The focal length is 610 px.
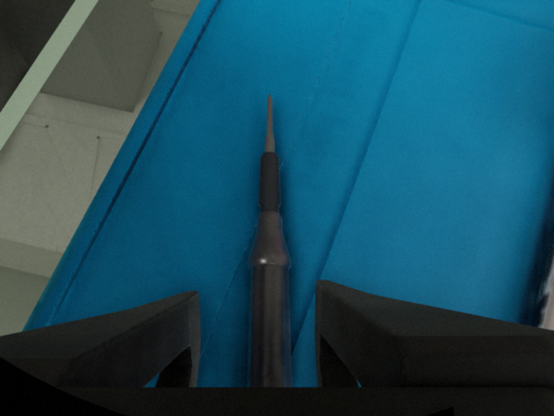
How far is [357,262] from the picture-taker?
15.7 cm

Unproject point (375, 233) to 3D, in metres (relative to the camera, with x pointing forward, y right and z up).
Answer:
(0.160, 0.026, -0.007)

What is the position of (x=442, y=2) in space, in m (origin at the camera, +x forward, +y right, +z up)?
(0.187, 0.050, 0.063)

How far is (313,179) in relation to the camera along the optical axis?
0.546 ft

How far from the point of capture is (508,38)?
182 millimetres

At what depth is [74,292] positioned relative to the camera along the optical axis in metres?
0.154

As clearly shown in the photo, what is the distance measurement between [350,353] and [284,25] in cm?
12.3

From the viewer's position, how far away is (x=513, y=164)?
167 mm

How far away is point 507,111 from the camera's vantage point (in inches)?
6.80

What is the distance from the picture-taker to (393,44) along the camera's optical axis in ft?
0.598

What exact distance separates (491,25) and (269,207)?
9.1 cm

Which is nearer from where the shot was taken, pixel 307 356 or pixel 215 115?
pixel 307 356

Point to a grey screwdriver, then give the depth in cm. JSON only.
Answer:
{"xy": [265, 369], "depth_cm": 13.6}

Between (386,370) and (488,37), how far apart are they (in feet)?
0.472

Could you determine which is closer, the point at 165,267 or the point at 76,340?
the point at 76,340

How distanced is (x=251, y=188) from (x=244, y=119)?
0.021 meters

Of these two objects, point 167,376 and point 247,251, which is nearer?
point 167,376

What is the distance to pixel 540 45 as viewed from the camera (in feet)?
0.594
